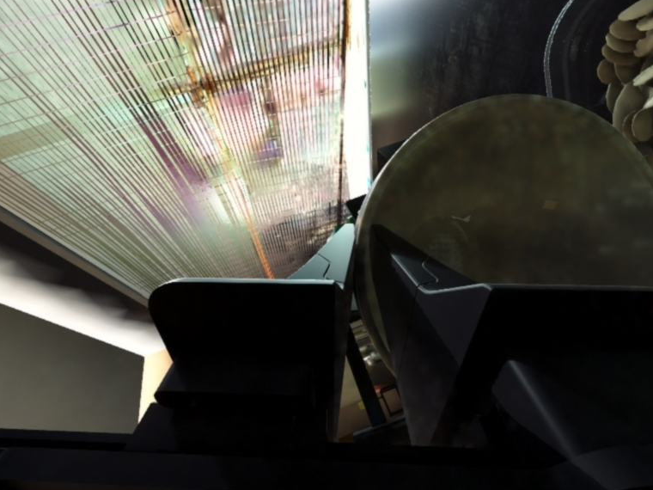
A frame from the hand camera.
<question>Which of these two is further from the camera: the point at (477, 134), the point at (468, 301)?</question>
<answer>I think the point at (477, 134).</answer>
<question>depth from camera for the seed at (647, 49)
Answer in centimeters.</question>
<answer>12.5cm, roughly.</answer>
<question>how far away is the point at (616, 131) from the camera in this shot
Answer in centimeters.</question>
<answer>The camera is 9.1cm from the point at (616, 131).</answer>
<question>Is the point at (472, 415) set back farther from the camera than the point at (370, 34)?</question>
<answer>no</answer>
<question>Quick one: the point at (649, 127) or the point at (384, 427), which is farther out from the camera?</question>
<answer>Probably the point at (384, 427).</answer>
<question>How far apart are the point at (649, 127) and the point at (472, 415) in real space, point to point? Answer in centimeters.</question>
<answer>About 17.9cm, straight-line.</answer>
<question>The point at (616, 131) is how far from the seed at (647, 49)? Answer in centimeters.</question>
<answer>Straight line: 7.9cm.</answer>
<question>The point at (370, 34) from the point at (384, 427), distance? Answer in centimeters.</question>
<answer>Best guess: 97.2cm.</answer>
